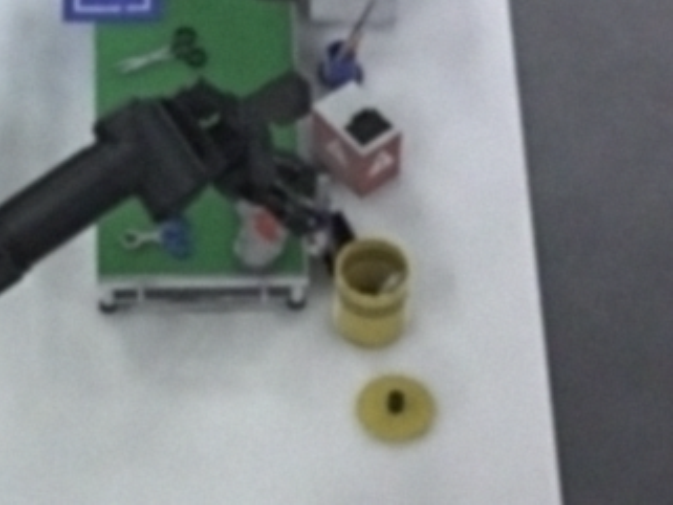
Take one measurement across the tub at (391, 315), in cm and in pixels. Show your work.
Real span ~ 13.1 cm
Edges: (369, 349), (374, 237)
Apparent span = sqrt((374 - 369)**2 + (349 - 237)**2) = 112 px
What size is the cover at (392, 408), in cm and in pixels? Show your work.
Real span ~ 8.6 cm
Edges: (356, 408), (433, 408)
Apparent span = 433 - 356 = 77 px
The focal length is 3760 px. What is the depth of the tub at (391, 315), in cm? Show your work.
Depth = focal length * real span / apparent span = 3760 * 13.1 / 112 = 439.8 cm
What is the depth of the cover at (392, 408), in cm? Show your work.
Depth = focal length * real span / apparent span = 3760 * 8.6 / 77 = 419.9 cm
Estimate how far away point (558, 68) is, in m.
5.53
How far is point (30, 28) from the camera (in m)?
4.60
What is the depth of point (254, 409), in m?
4.24
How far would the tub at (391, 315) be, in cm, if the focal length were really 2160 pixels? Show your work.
Depth = focal length * real span / apparent span = 2160 * 13.1 / 112 = 252.6 cm
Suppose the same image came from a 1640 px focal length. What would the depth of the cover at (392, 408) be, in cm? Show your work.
Depth = focal length * real span / apparent span = 1640 * 8.6 / 77 = 183.2 cm
